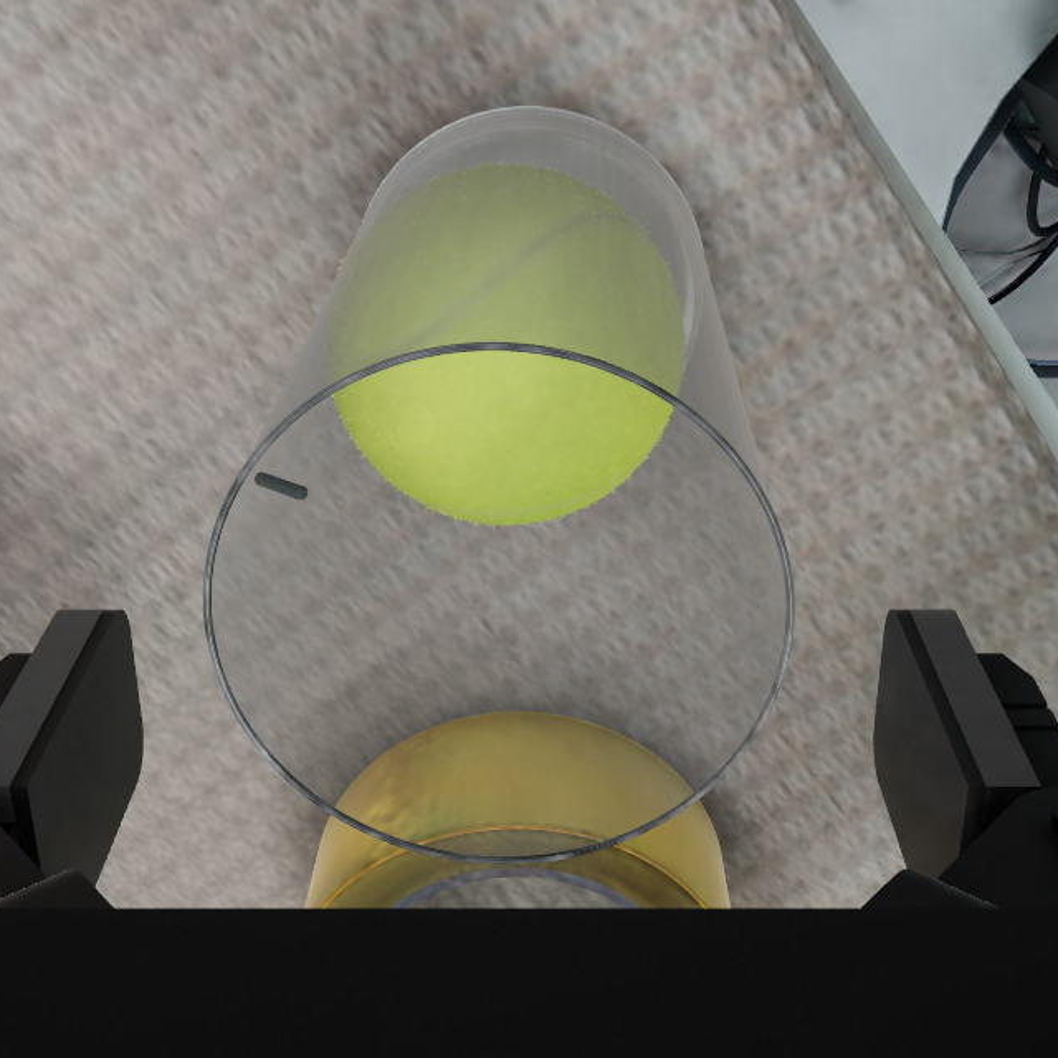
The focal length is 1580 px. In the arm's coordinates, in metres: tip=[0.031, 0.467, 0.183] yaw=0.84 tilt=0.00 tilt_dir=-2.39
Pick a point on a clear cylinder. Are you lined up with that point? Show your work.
Clear cylinder: at (452, 632)
Spot straight below the gripper: (521, 396)
Error right in the image ≈ -0.011 m
Error up in the image ≈ -0.038 m
Image right, in the arm's axes = (cos(yaw), sin(yaw)) = (cos(0.84), sin(0.84)) = (0.667, 0.745)
Image up, in the arm's axes = (-sin(yaw), cos(yaw)) = (-0.745, 0.667)
Move = error right · image right + error up · image up = -0.011 · (0.667, 0.745) + (-0.038) · (-0.745, 0.667) = (0.021, -0.034) m
Target = tip + move = (0.031, 0.467) + (0.021, -0.034) = (0.052, 0.433) m
Distance to move = √(0.021² + (-0.034)²) = 0.040 m
Lined up (within 0.02 m)? 0.040 ≥ 0.02, so no
